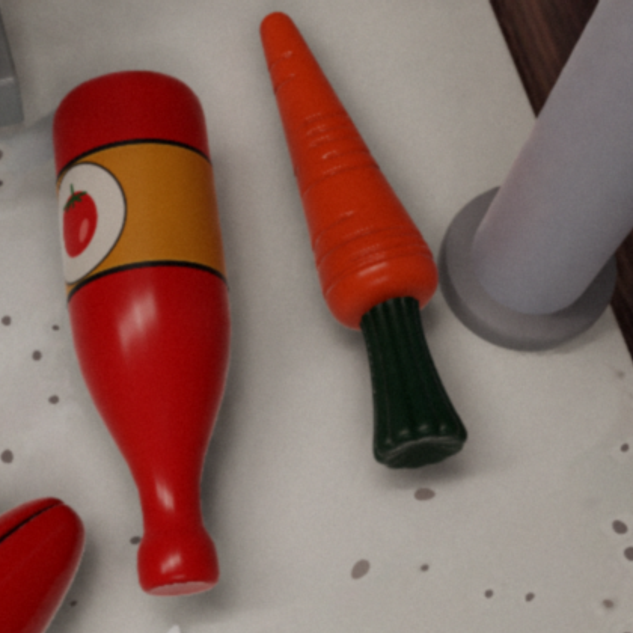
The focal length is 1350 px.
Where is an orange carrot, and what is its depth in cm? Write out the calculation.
Location: (385, 296)
Edges: (312, 251), (412, 219)
Span in the image = √((412 - 312)² + (251 - 219)²) = 105 px
True span ≈ 2.3 cm
Distance from the camera = focal length · true span / span in the image = 1350 · 2.3 / 105 = 29.6 cm
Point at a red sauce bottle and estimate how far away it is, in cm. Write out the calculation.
Location: (159, 339)
Edges: (126, 70), (175, 596)
Span in the image = √((175 - 126)² + (596 - 70)²) = 528 px
True span ≈ 11.1 cm
Distance from the camera = focal length · true span / span in the image = 1350 · 11.1 / 528 = 28.4 cm
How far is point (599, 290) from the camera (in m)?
0.304
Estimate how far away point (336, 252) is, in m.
0.291
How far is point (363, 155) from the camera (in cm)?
30.2
